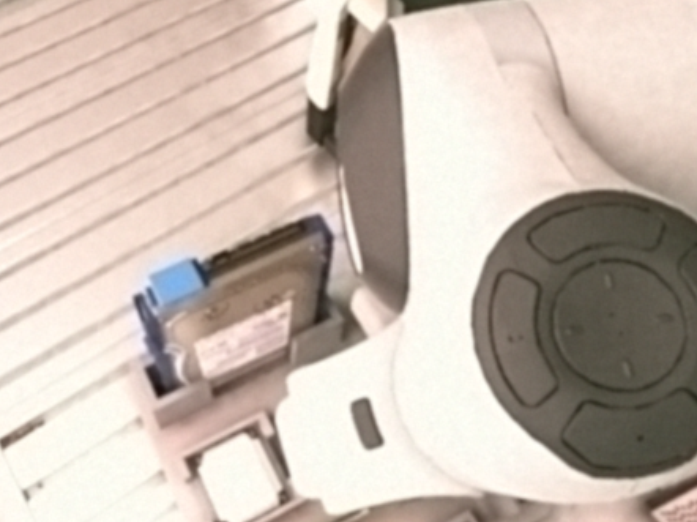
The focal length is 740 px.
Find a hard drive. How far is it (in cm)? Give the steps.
Location: (188, 333)
Endpoints: (145, 347), (330, 265)
Size in pixels = sqrt((330 - 145)**2 + (347 - 265)**2) = 202 px
Actual size ~ 11.8 cm
Distance = focal length * actual size / size in pixels = 740 * 11.8 / 202 = 43.2 cm
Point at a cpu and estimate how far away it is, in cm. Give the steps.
Location: (242, 481)
Endpoints: (220, 443), (258, 518)
Size in pixels = sqrt((258 - 220)**2 + (518 - 443)**2) = 84 px
Actual size ~ 5.2 cm
Distance = focal length * actual size / size in pixels = 740 * 5.2 / 84 = 45.8 cm
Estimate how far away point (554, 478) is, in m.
0.188
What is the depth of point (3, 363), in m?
0.530
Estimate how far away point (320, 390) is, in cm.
32.6
